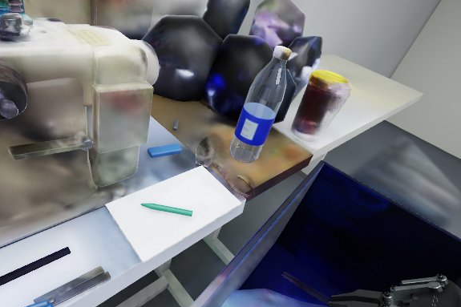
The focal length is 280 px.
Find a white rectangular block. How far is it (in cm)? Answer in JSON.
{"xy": [204, 206], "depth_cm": 46.7}
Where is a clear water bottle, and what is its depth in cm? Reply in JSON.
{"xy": [260, 122], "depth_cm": 53.3}
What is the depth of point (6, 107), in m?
0.259
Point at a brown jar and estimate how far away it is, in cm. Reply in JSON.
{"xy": [317, 112], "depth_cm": 68.1}
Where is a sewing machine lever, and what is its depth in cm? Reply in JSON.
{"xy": [77, 142], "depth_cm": 34.8}
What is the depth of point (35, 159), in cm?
34.5
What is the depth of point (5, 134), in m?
0.303
